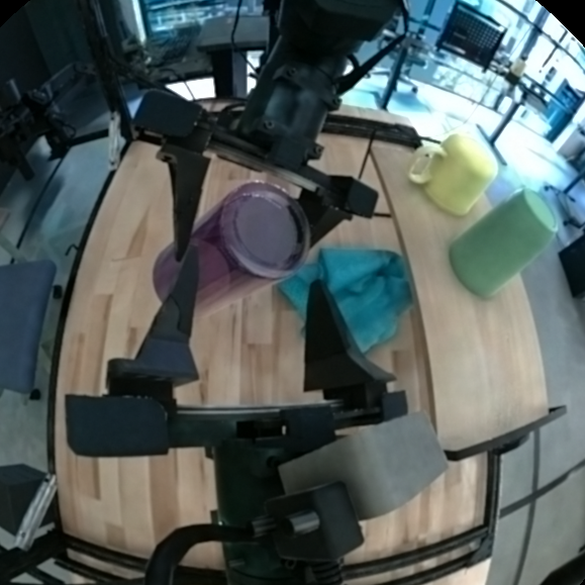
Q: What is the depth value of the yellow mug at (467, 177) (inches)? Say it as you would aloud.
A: Ten inches
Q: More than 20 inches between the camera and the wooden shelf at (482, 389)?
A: No
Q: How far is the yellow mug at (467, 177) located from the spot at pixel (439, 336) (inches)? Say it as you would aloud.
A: Eight inches
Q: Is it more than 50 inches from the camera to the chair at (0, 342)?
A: No
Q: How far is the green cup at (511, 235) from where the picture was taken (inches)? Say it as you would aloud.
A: Eight inches
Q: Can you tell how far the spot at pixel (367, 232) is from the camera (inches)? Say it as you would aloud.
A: Nineteen inches
